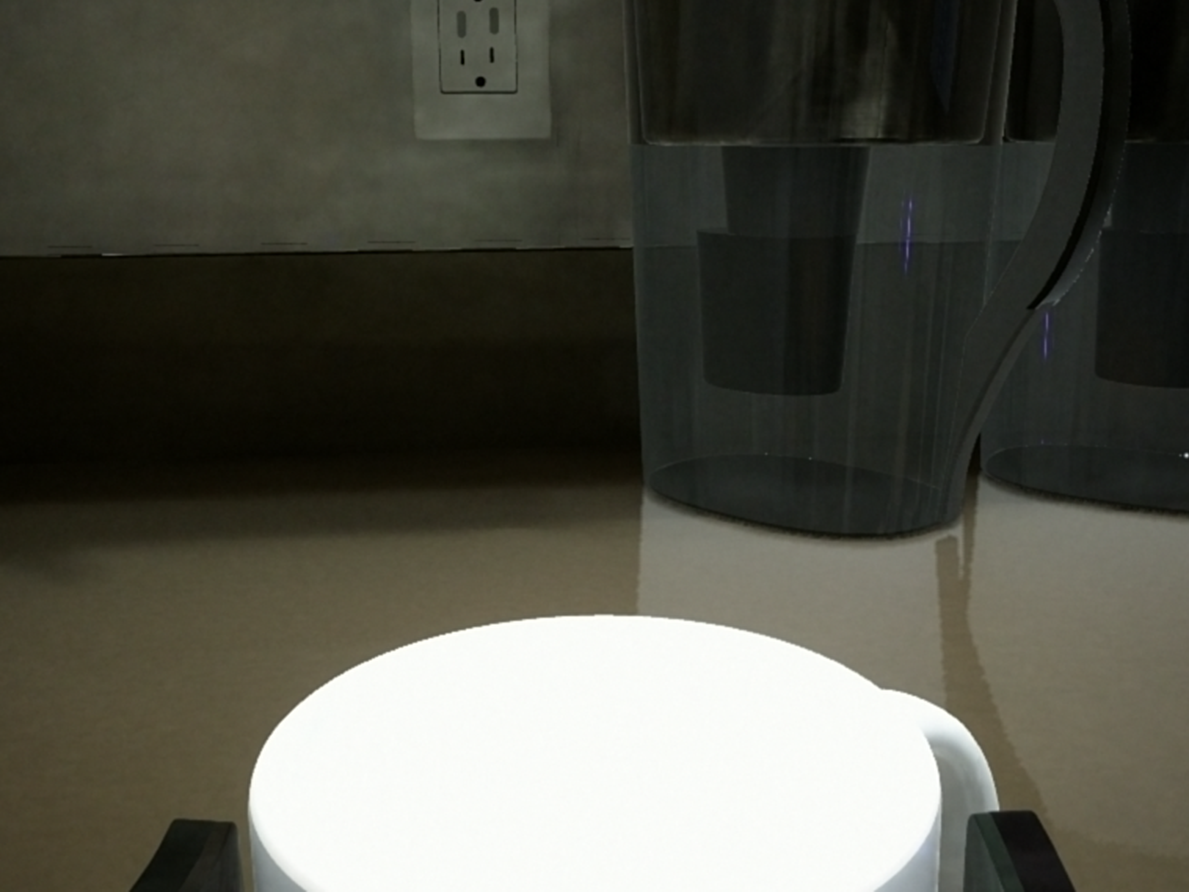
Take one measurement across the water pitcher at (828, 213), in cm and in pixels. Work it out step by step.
True size ≈ 19.9 cm
Endpoints: (632, 222), (1111, 201)
Size in pixels = sqrt((1111 - 632)^2 + (222 - 201)^2) = 479 px
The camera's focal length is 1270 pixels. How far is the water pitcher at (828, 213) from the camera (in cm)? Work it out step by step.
Distance = focal length * true size / size in pixels = 1270 * 19.9 / 479 = 52.8 cm
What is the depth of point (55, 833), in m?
0.311
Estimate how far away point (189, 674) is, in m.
0.401
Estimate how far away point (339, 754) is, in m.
0.155
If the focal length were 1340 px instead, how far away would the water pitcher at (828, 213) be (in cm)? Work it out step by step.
Distance = focal length * true size / size in pixels = 1340 * 19.9 / 479 = 55.7 cm
